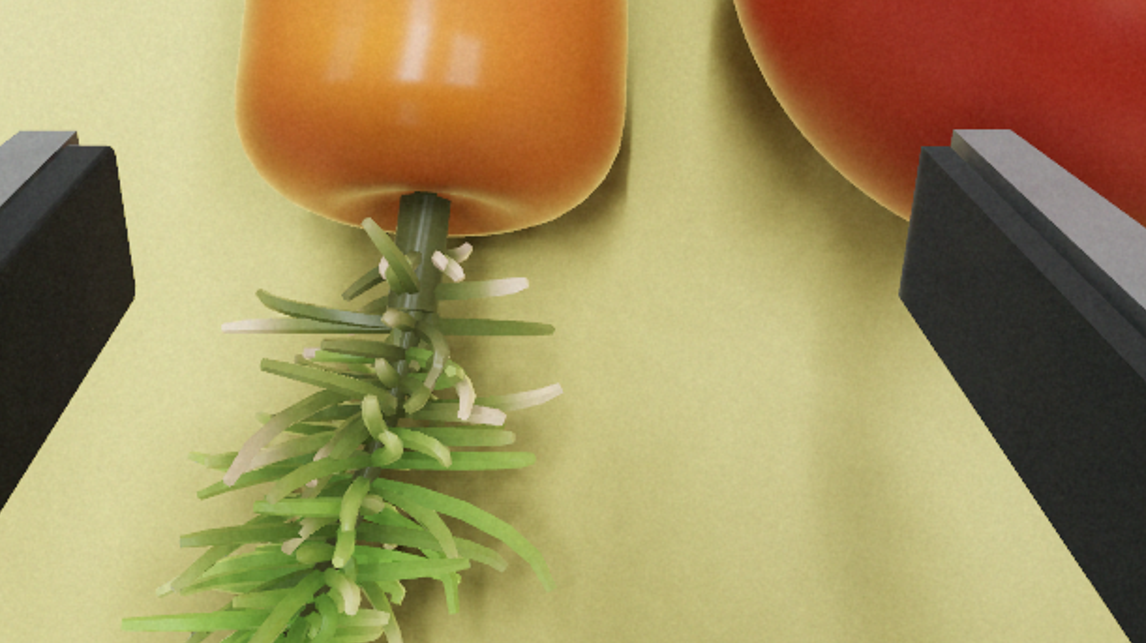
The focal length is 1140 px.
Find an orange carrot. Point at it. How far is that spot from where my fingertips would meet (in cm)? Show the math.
Where the fingertips would meet: pixel (516, 219), depth ≈ 8.4 cm
Orange carrot: pixel (439, 27), depth ≈ 11.5 cm
Forward = object depth - fingertip depth = 11.5 - 8.4 = 3.1 cm
Right of the fingertips ≈ -0.8 cm
Down from the fingertips ≈ -1.9 cm
Straight-line distance = √(forward² + right² + down²) = √(3.1² + (-0.8)² + (-1.9)²) = 3.7 cm
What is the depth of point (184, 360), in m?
0.166
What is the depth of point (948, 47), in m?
0.093
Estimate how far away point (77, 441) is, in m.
0.168
